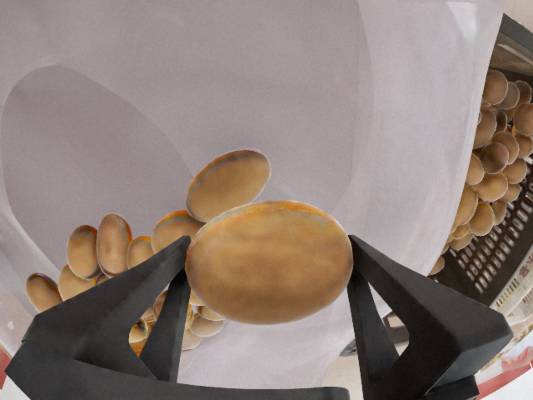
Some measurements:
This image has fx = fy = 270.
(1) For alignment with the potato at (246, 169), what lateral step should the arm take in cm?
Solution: 1.5 cm left
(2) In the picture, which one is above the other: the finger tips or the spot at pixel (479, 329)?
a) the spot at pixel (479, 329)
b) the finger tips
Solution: b
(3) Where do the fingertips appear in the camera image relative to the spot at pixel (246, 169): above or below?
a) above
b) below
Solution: b
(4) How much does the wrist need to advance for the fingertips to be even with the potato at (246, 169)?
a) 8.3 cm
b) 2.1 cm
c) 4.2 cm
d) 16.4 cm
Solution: a
